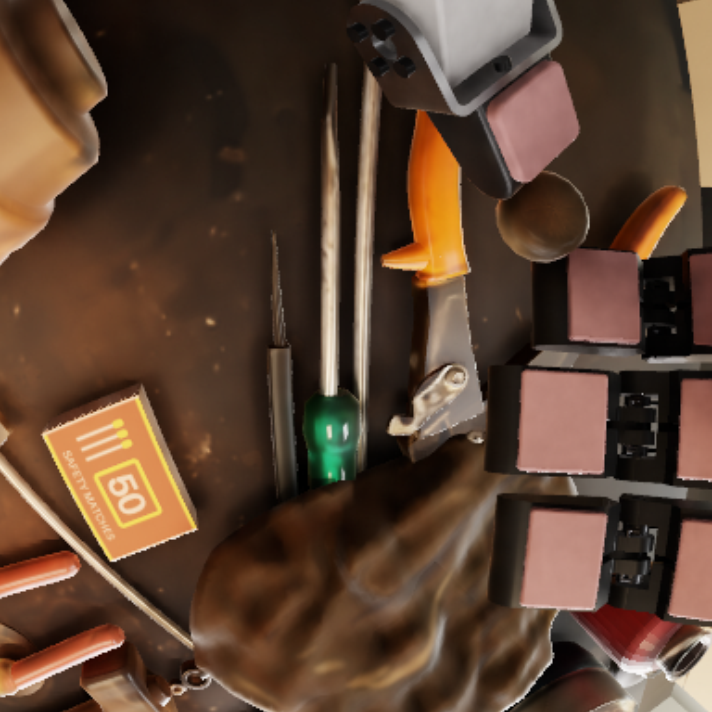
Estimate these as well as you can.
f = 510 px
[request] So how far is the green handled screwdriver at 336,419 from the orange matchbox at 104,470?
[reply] Approximately 8.8 centimetres.
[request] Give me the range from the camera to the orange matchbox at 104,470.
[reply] Its depth is about 16.7 centimetres.
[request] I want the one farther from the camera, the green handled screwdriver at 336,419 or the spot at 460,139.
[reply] I'd go with the green handled screwdriver at 336,419.
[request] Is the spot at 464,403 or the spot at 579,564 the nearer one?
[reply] The spot at 579,564 sits closer.
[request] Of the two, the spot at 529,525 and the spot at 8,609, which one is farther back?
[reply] The spot at 8,609 sits farther back.
